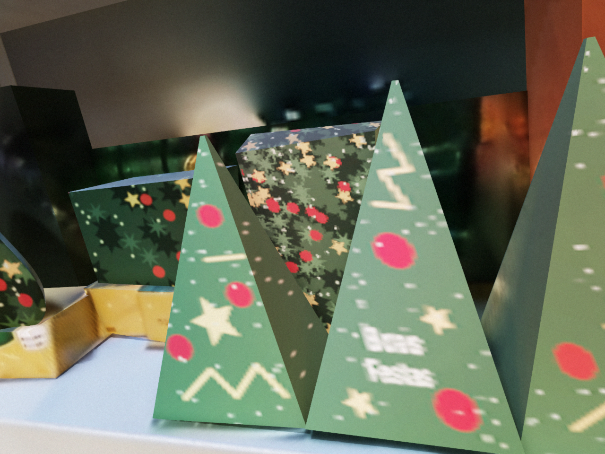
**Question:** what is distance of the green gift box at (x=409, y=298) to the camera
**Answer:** 6.3in.

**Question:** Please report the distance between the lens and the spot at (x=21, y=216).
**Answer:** 13.4in.

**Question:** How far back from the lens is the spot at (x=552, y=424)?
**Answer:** 5.9in.

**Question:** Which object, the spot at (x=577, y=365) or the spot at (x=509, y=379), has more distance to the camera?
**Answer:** The spot at (x=509, y=379).

